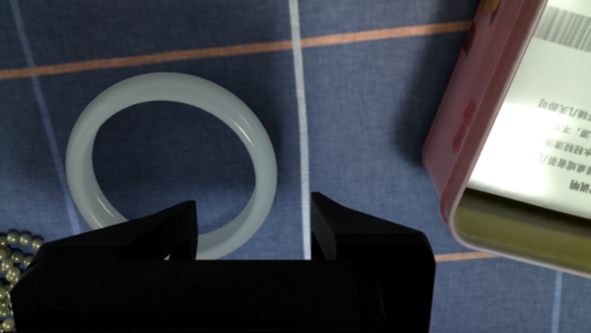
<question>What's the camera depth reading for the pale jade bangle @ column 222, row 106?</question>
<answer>8.8 inches</answer>
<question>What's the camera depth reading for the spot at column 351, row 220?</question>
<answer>6.0 inches</answer>
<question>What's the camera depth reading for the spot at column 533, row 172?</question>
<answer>9.6 inches</answer>
